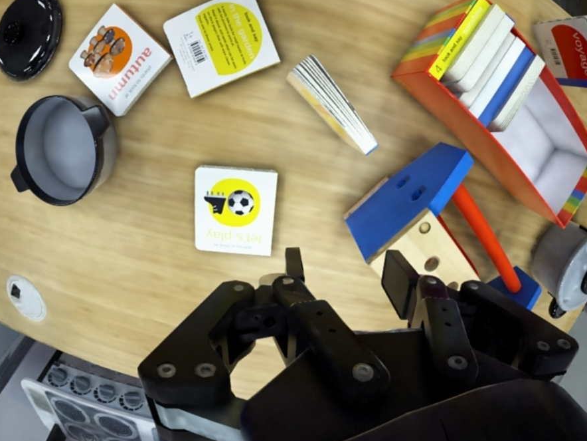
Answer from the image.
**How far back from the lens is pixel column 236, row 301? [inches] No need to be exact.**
4 in

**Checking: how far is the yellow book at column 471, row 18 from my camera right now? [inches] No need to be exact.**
8 in

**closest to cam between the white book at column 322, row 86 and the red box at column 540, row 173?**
the white book

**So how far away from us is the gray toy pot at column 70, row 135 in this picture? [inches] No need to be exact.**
13 in

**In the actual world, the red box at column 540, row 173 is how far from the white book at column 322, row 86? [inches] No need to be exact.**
14 in

